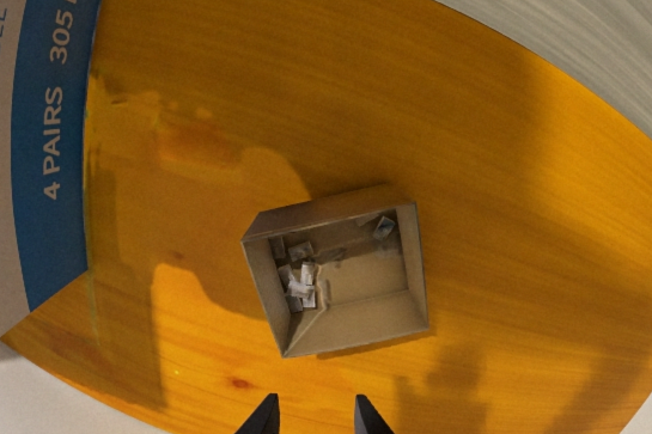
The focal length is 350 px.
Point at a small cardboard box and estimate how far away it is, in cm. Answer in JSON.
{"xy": [358, 312], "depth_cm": 32.5}
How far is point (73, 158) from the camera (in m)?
0.297
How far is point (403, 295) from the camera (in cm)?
33.5
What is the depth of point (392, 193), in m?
0.283
